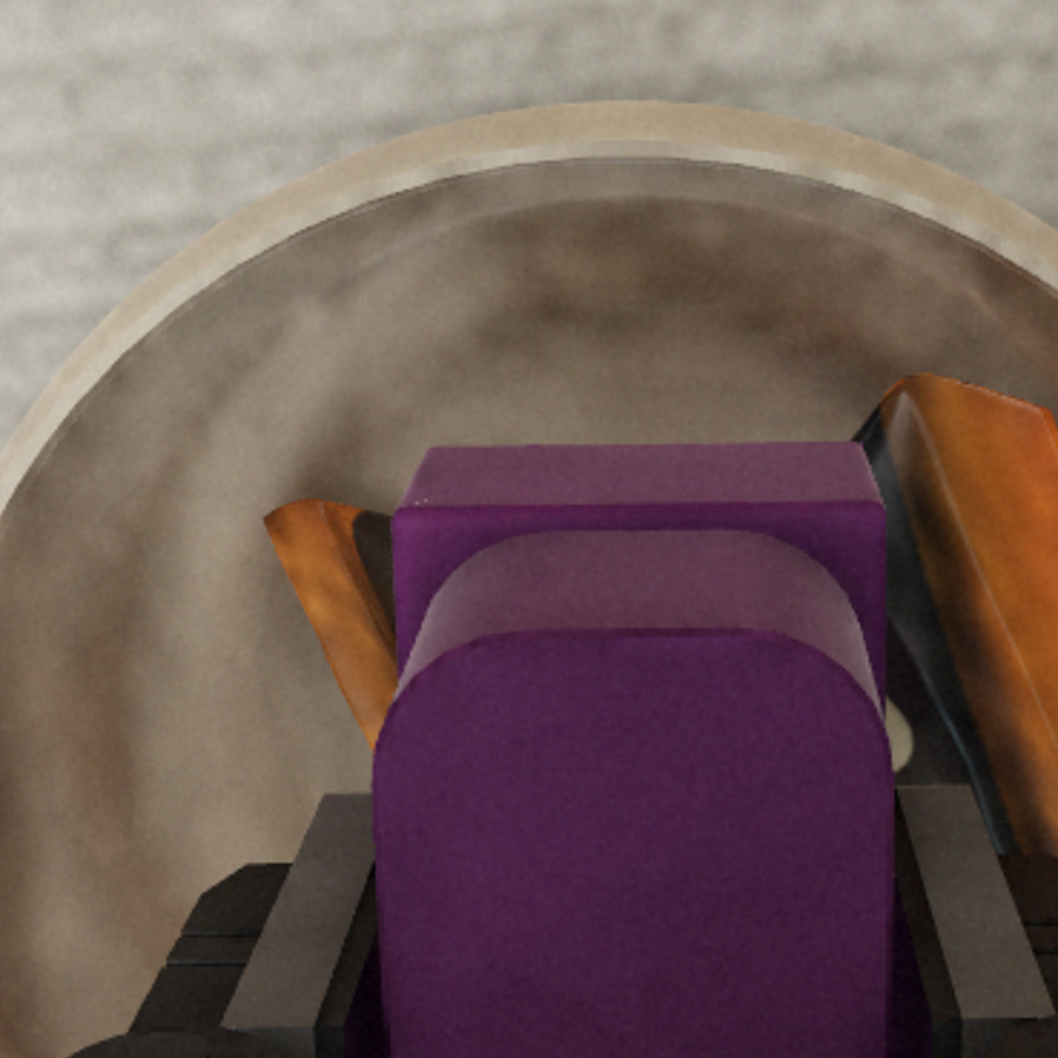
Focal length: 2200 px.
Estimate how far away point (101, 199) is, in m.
0.215
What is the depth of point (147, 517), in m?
0.193
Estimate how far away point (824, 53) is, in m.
0.211
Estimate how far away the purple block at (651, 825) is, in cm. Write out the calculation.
Real size ≈ 2.8 cm
Edge pixels: (372, 825), (893, 825)
Size in the image = 893 - 372 = 521 px
Depth = focal length * real size / size in the image = 2200 * 2.8 / 521 = 11.8 cm
